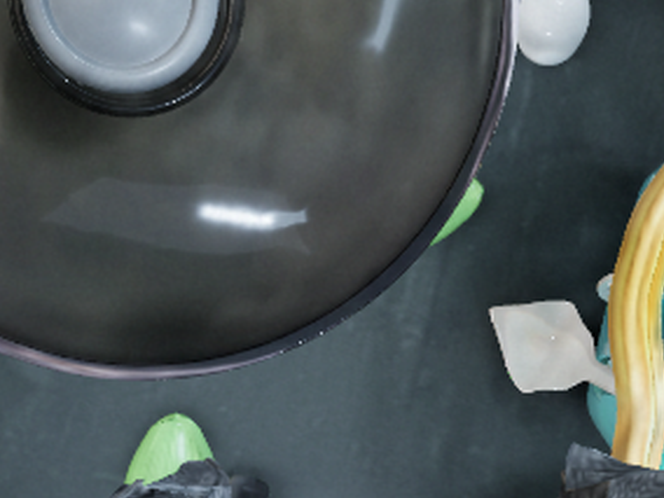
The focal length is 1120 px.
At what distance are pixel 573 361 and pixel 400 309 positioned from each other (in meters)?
0.07

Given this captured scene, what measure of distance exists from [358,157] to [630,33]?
0.983 feet

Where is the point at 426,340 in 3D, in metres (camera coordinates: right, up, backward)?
(0.036, -0.035, -0.428)

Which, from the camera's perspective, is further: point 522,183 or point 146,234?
point 522,183

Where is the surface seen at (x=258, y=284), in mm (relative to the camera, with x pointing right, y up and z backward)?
(-12, -6, -180)

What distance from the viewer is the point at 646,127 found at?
0.45m

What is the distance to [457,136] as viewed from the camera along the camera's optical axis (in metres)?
0.18

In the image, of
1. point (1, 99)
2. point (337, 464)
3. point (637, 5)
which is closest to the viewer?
point (1, 99)

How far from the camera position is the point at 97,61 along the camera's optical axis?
0.15 metres

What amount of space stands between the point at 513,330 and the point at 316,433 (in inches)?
3.35

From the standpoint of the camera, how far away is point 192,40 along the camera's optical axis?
15.5 centimetres

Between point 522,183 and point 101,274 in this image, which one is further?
point 522,183

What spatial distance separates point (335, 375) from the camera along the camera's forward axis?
1.378ft

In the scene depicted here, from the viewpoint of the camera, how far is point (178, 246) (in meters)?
0.17

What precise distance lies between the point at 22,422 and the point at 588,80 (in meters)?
0.25

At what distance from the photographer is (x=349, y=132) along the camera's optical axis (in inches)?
6.92

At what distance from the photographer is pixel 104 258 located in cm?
17.5
